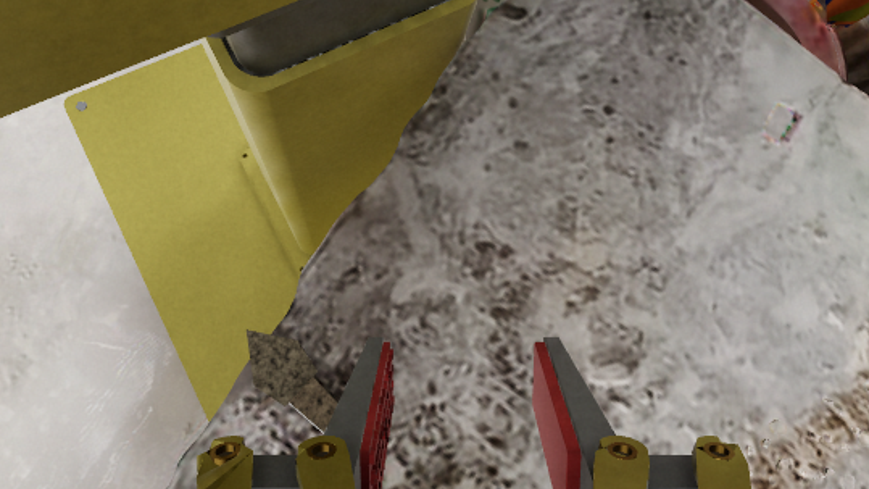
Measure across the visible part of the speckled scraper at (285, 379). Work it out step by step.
Actual size ≈ 2.6 cm
Edges: (273, 398), (305, 352)
Apparent size = √((305 − 273)² + (398 − 352)²) = 56 px
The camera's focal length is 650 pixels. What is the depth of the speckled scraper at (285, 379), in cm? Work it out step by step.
Depth = focal length × actual size / apparent size = 650 × 2.6 / 56 = 30.2 cm
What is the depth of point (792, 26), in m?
0.912
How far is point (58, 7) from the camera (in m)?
0.178
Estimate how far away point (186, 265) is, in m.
0.791
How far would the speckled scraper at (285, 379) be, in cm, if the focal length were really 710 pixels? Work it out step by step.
Depth = focal length × actual size / apparent size = 710 × 2.6 / 56 = 33.0 cm
